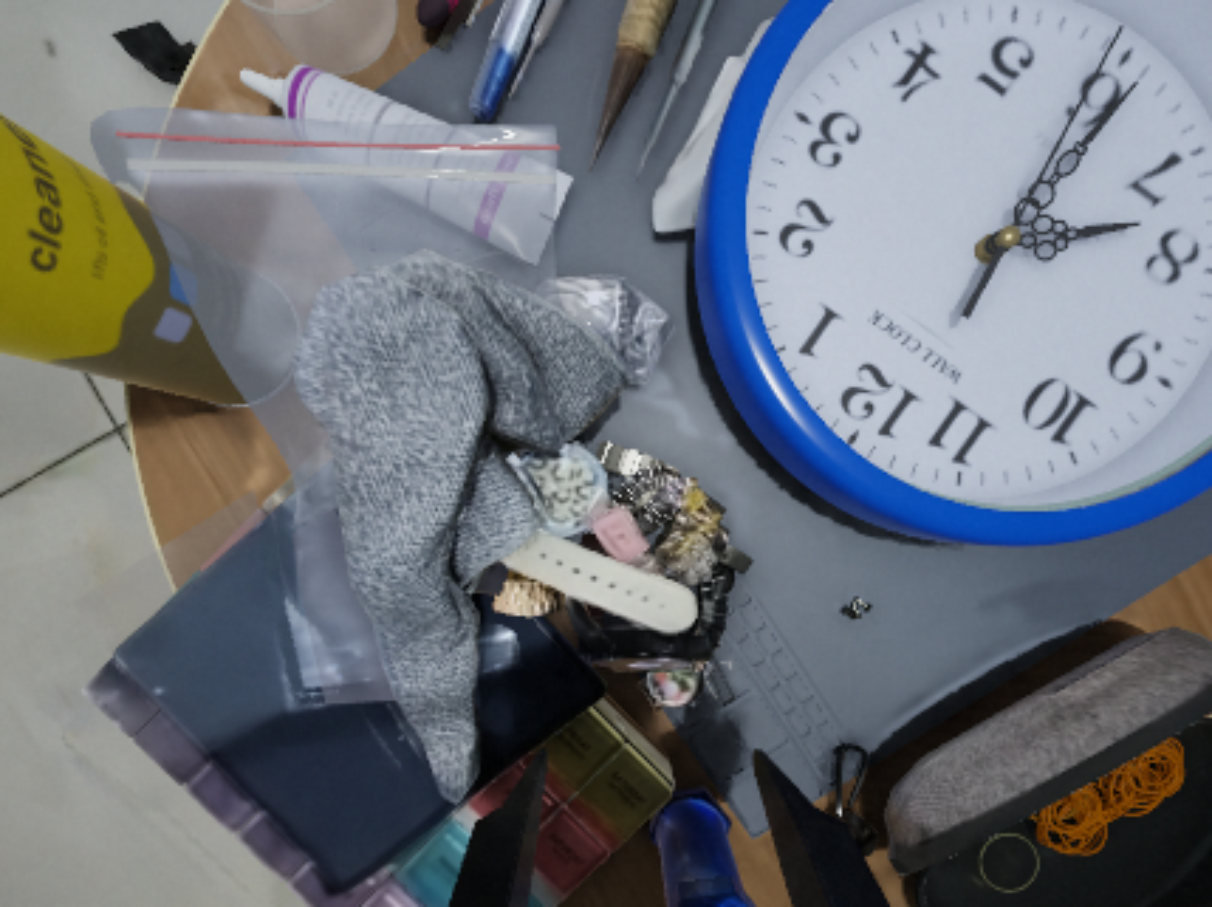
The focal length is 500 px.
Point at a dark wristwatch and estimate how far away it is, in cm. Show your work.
Position in the image: (679, 654)
Edge pixels: (579, 648), (709, 648)
Size in the image = 709 − 579 = 130 px
True size ≈ 5.2 cm
Distance = focal length × true size ÷ size in the image = 500 × 5.2 ÷ 130 = 20.0 cm
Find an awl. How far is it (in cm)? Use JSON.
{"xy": [645, 15], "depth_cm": 21.2}
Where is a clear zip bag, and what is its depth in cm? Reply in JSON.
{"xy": [382, 190], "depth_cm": 15.6}
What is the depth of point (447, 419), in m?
0.147
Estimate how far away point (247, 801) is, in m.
0.218
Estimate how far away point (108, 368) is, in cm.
17.1
